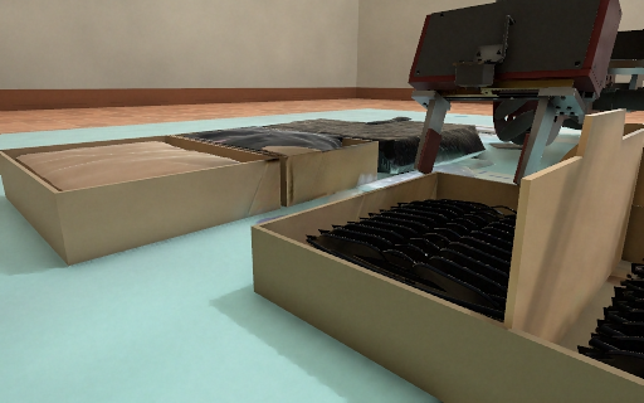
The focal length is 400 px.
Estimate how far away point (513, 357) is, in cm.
14.5
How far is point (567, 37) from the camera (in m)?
0.312
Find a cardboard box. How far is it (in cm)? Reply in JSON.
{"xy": [111, 205], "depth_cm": 30.8}
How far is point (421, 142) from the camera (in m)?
0.391
